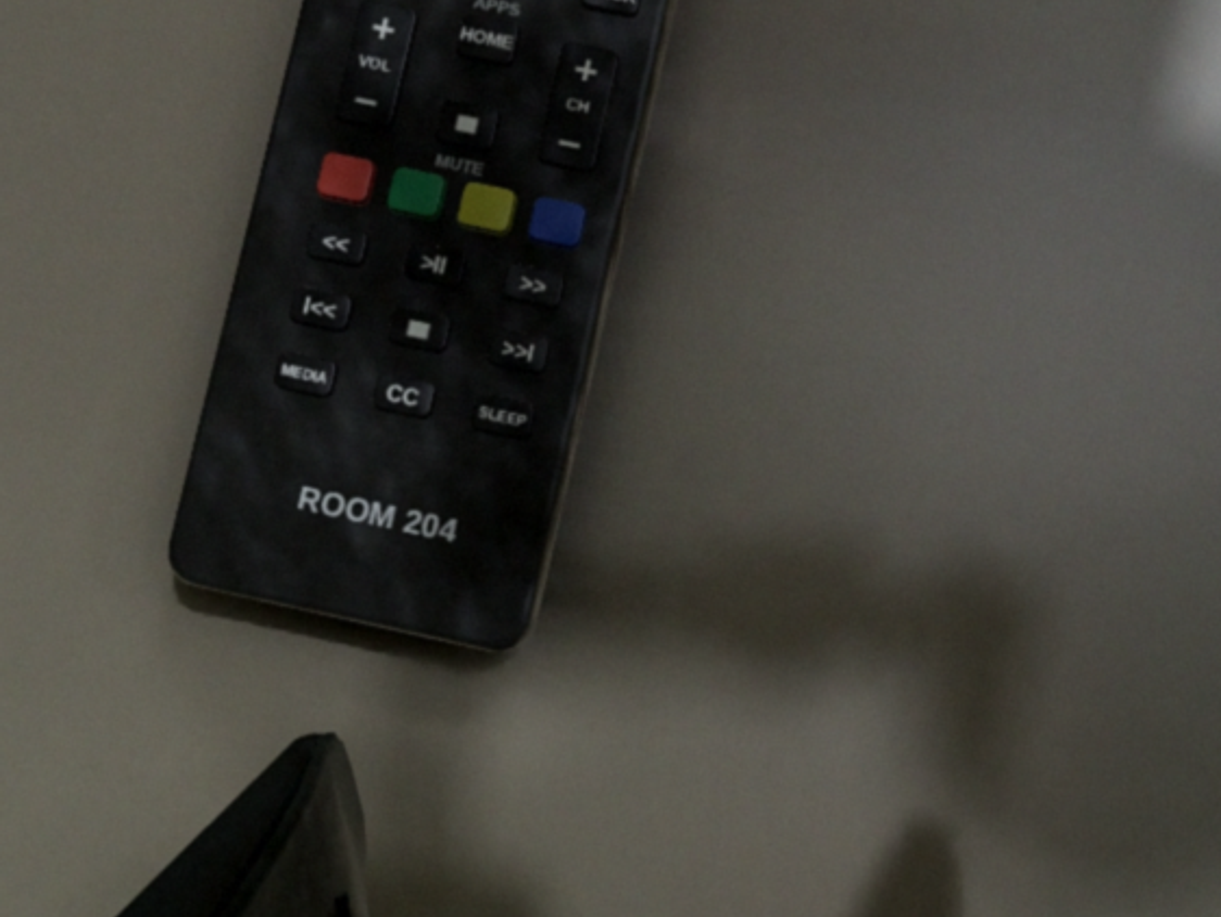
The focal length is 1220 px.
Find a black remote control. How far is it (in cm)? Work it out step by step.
Position in the image: (442, 513)
Endpoints: (243, 242), (603, 323)
Size in pixels = sqrt((603 - 243)^2 + (323 - 242)^2) = 369 px
Real size: about 5.0 cm
Depth = focal length * real size / size in pixels = 1220 * 5.0 / 369 = 16.5 cm
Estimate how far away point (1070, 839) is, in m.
0.17
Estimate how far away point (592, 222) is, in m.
0.16
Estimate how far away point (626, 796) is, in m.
0.17
